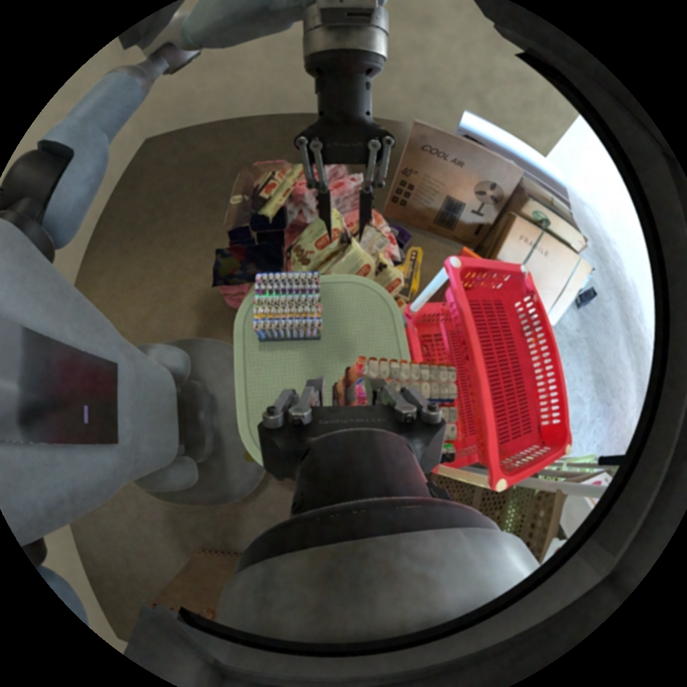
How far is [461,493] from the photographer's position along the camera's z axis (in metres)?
0.949

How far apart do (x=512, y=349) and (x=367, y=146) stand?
584mm

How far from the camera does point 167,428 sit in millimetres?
299

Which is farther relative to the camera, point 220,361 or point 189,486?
point 220,361

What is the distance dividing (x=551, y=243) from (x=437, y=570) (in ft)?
4.765

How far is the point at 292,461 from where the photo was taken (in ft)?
0.333

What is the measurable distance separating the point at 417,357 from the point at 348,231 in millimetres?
435

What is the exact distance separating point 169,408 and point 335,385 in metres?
0.265

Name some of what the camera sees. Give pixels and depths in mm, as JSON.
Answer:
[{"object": "red basket rack", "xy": [492, 376], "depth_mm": 535}, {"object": "large fan carton", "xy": [458, 208], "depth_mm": 1125}]

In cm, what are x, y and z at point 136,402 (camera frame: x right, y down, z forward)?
(-22.6, 6.5, 22.0)

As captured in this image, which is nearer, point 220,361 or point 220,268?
point 220,361

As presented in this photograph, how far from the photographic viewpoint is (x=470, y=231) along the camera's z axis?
1.211 meters

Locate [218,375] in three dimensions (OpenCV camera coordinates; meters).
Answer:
(-0.374, 0.095, 0.722)

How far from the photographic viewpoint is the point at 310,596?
0.074ft

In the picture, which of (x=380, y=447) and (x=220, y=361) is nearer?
(x=380, y=447)

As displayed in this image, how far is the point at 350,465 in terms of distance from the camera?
70mm

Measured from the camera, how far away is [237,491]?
2.116ft

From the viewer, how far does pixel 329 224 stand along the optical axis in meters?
0.255
